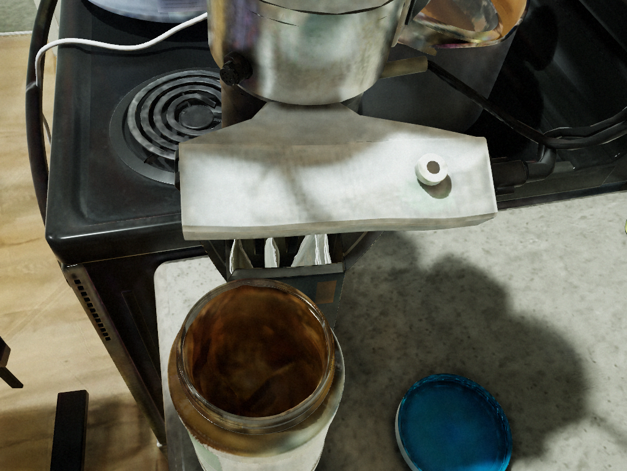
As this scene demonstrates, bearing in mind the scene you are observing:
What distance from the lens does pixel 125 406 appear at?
4.255ft

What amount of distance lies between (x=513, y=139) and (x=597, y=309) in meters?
0.20

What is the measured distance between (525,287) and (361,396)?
0.21 m

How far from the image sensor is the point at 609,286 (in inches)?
21.58

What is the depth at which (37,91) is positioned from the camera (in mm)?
693

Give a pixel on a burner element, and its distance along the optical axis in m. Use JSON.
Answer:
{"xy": [195, 119], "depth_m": 0.573}

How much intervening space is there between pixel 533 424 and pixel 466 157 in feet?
1.07

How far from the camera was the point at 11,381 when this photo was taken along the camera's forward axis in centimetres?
61.8

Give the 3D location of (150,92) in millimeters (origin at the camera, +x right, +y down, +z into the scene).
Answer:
(-188, -164, 611)

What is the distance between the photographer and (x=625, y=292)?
0.54 m

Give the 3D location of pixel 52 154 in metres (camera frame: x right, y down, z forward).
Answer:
(-0.262, -0.082, 0.533)

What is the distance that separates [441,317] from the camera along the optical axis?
20.17 inches

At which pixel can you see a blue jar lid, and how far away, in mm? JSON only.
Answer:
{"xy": [441, 428], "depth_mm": 448}

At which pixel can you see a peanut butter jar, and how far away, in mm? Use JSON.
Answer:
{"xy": [250, 378], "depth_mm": 380}

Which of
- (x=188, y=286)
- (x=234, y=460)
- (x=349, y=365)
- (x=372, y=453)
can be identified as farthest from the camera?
(x=188, y=286)

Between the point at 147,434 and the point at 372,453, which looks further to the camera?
the point at 147,434

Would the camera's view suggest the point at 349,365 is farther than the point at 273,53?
Yes

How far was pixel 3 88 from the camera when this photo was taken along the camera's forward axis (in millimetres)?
1940

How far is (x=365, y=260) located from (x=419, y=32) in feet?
0.73

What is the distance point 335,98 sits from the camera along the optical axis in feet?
0.77
